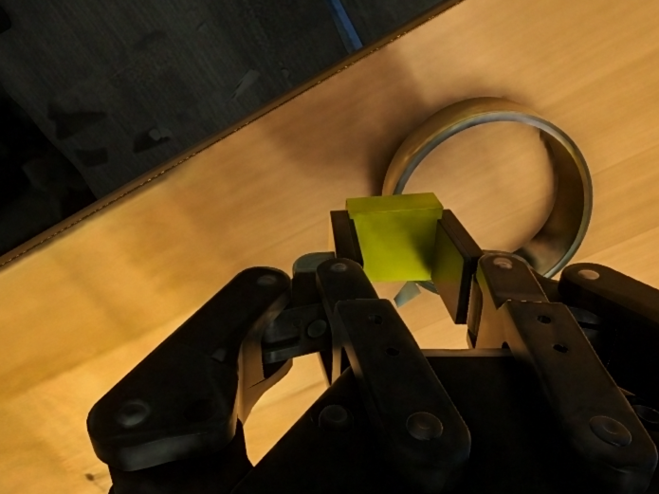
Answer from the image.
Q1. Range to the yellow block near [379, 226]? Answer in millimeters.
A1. 160 mm

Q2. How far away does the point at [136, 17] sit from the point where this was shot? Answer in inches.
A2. 37.6 in

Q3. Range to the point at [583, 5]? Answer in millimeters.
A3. 202 mm

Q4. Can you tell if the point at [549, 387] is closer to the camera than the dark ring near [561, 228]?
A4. Yep

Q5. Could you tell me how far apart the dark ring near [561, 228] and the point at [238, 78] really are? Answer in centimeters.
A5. 92.0 cm

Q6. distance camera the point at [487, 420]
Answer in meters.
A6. 0.086 m

